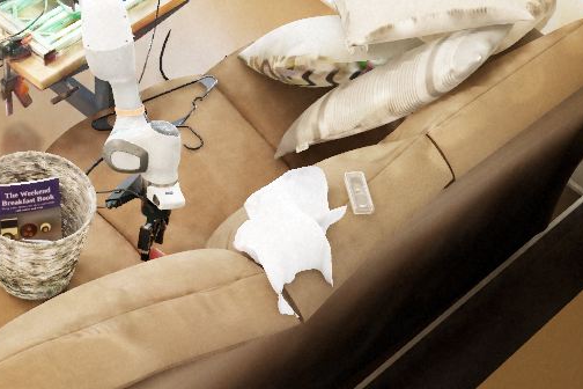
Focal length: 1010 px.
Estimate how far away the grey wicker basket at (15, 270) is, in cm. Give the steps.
Real size ≈ 34.6 cm
Opposite edges: (17, 151), (63, 289)
Size in pixels = √((63 - 17)² + (289 - 151)²) = 145 px
Distance from the camera = focal length · real size / size in pixels = 1010 · 34.6 / 145 = 241.0 cm
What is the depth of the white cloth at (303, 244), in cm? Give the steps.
Real size ≈ 27.3 cm
Opposite edges: (263, 187), (332, 285)
Size in pixels = √((332 - 263)² + (285 - 187)²) = 120 px
Distance from the camera = focal length · real size / size in pixels = 1010 · 27.3 / 120 = 229.8 cm
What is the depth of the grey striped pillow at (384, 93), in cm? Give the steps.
Real size ≈ 68.2 cm
Opposite edges: (277, 149), (511, 29)
Size in pixels = √((511 - 277)² + (149 - 29)²) = 263 px
Distance from the camera = focal length · real size / size in pixels = 1010 · 68.2 / 263 = 261.9 cm
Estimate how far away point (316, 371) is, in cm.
259.7
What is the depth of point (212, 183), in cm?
274.1
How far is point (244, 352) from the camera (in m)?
2.174
